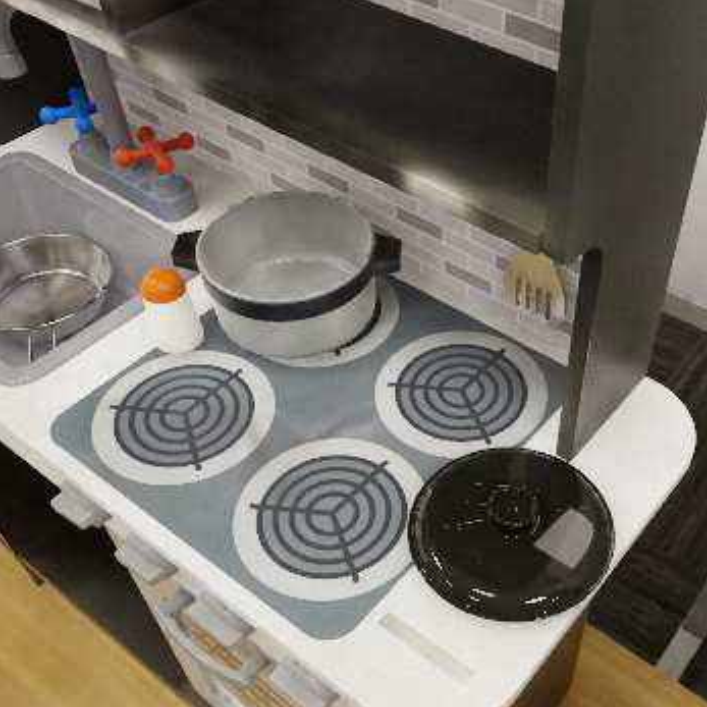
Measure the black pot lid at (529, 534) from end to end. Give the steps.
Real size ≈ 12.2 cm
Opposite edges: (407, 534), (614, 534)
Size in pixels = 614 - 407 = 207 px
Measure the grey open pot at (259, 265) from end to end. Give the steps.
Real size ≈ 12.8 cm
Opposite edges: (220, 320), (362, 213)
Size in pixels = sqrt((362 - 220)^2 + (320 - 213)^2) = 178 px
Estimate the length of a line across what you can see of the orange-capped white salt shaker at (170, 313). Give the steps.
Real size ≈ 6.2 cm
Opposite edges: (154, 269), (185, 352)
Size in pixels = sqrt((185 - 154)^2 + (352 - 269)^2) = 89 px
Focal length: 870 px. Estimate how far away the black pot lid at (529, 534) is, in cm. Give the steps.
Depth = focal length * real size / size in pixels = 870 * 12.2 / 207 = 51.3 cm
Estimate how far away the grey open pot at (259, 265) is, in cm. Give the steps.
Depth = focal length * real size / size in pixels = 870 * 12.8 / 178 = 62.6 cm
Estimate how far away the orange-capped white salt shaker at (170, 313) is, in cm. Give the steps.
Depth = focal length * real size / size in pixels = 870 * 6.2 / 89 = 60.6 cm
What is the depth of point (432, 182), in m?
0.415
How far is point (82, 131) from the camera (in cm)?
70.5
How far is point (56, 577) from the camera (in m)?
1.007
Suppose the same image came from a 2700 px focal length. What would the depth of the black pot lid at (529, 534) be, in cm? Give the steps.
Depth = focal length * real size / size in pixels = 2700 * 12.2 / 207 = 159.1 cm
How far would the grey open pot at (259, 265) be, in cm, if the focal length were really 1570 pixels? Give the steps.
Depth = focal length * real size / size in pixels = 1570 * 12.8 / 178 = 112.9 cm
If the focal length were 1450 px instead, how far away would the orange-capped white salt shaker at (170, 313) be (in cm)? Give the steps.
Depth = focal length * real size / size in pixels = 1450 * 6.2 / 89 = 101.0 cm
